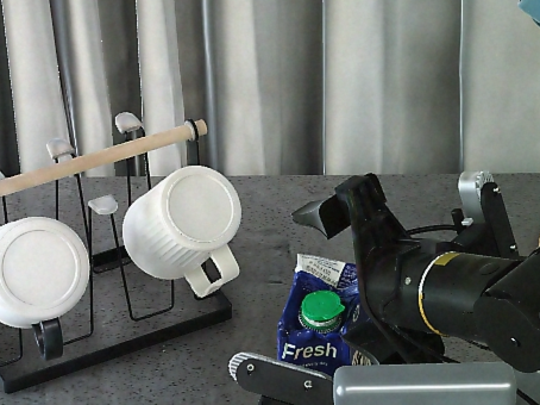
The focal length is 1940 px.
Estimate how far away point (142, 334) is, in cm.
175.9
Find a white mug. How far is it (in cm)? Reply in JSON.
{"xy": [52, 279], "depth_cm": 162.5}
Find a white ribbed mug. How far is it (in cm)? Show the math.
Location: (201, 215)
Edges: (155, 187), (226, 282)
Size in pixels = √((226 − 155)² + (282 − 187)²) = 119 px
True size ≈ 10.2 cm
Distance = focal length × true size / size in pixels = 1940 × 10.2 / 119 = 166.3 cm
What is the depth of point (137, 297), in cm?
180.2
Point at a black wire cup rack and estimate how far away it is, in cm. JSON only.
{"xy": [144, 144], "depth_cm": 169.8}
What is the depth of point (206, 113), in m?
2.010
